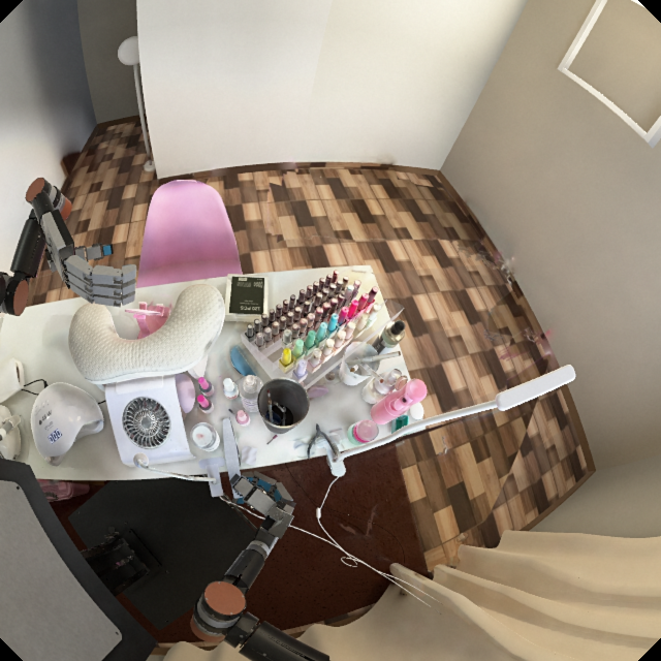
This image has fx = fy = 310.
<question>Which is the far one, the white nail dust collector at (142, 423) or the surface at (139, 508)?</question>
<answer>the surface at (139, 508)</answer>
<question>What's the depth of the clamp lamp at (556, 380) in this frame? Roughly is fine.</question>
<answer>16 inches</answer>
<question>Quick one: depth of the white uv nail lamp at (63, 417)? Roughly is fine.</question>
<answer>18 inches</answer>
